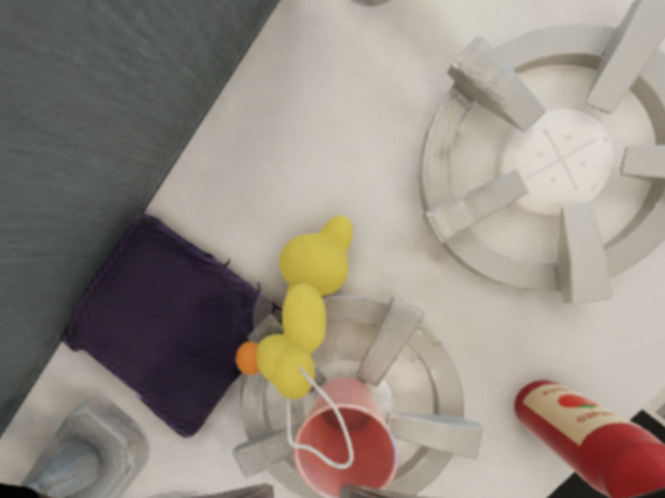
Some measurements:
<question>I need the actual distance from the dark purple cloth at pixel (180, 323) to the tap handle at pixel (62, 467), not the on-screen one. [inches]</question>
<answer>4.1 in.</answer>
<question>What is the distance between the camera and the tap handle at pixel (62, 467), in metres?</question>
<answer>0.156 m.</answer>
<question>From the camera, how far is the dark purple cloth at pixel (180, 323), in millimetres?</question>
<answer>190 mm.</answer>
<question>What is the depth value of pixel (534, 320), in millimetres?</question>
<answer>194 mm.</answer>
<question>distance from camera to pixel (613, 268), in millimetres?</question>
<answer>186 mm.</answer>
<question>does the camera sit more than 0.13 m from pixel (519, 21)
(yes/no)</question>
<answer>Yes.</answer>
